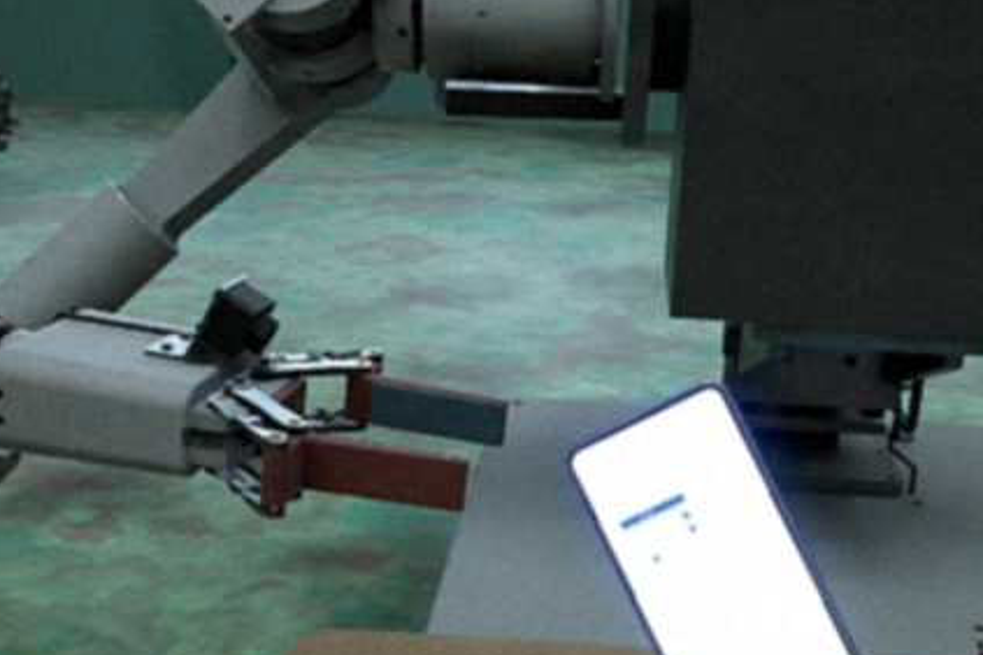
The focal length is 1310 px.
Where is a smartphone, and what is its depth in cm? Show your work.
Location: (714, 577)
Edge pixels: (644, 626), (806, 548)
Size in the image = √((806 - 644)² + (626 - 548)²) = 180 px
Actual size ≈ 7.8 cm
Distance from the camera = focal length · actual size / size in the image = 1310 · 7.8 / 180 = 56.8 cm
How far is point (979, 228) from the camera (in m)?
0.82
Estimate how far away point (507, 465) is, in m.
1.13
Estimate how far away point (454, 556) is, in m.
0.95
